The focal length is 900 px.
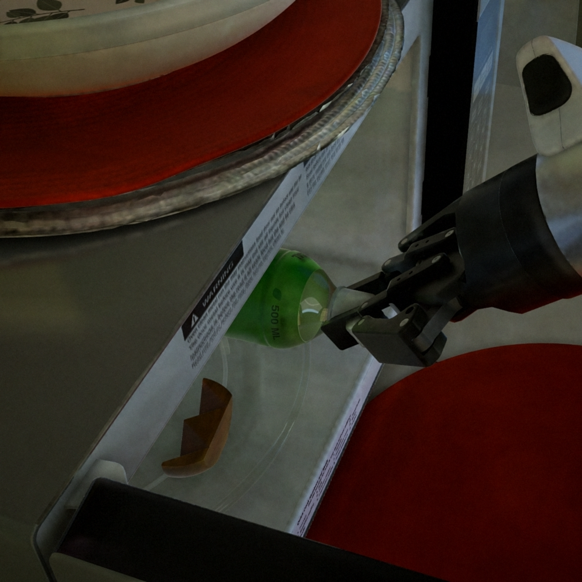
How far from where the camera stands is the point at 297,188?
1.415 feet

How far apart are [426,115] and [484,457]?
251mm

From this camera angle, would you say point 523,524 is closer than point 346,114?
No

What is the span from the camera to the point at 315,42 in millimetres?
471

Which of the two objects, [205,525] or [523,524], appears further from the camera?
[523,524]

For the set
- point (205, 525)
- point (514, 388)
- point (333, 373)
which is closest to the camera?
point (205, 525)

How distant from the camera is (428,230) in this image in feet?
1.858

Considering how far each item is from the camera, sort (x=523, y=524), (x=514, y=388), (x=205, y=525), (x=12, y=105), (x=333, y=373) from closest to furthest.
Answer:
(x=205, y=525)
(x=12, y=105)
(x=523, y=524)
(x=333, y=373)
(x=514, y=388)

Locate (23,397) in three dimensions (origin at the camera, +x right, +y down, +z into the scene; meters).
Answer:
(-0.093, 0.037, 0.315)

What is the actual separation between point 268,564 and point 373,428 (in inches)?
16.59

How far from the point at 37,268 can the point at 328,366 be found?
1.079ft

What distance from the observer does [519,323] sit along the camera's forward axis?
758 mm

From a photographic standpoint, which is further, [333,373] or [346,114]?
[333,373]

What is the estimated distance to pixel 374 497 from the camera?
63.4 centimetres

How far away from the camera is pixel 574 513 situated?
615 millimetres

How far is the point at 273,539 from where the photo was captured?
0.881 ft

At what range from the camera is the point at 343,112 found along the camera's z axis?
43.6 cm

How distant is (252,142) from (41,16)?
0.174 metres

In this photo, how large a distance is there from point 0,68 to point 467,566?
420 millimetres

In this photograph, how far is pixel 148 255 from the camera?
1.210 ft

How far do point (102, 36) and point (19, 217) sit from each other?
0.083m

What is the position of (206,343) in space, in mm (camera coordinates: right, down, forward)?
(-35, 22, 370)

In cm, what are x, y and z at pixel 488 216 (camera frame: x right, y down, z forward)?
(10.1, -3.8, 46.0)
